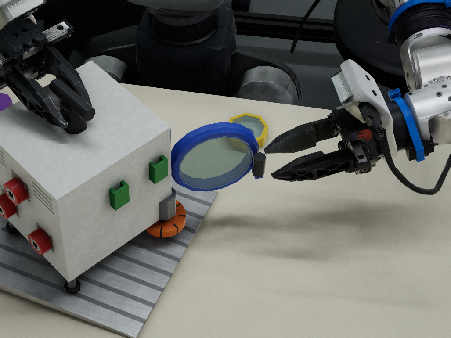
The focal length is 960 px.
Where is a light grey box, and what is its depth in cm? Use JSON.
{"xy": [109, 164], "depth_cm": 85.8}
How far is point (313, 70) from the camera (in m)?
2.31
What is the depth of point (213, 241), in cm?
100.4
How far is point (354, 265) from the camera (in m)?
0.98
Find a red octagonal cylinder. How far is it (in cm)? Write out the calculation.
Pixel: (20, 192)
Edges: (9, 180), (22, 201)
Size in the image = √((22 − 9)² + (201 − 180)²) = 25 px
Actual size ≈ 2.3 cm
Depth = focal length × actual size ÷ size in the image = 960 × 2.3 ÷ 25 = 88.3 cm
